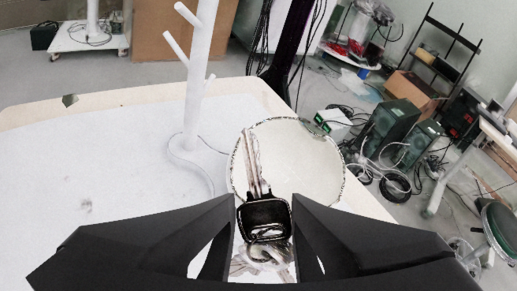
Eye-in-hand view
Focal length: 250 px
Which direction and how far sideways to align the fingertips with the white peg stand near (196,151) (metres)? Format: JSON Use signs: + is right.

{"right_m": -0.099}

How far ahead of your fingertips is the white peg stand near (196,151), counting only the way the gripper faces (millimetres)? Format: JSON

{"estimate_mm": 222}

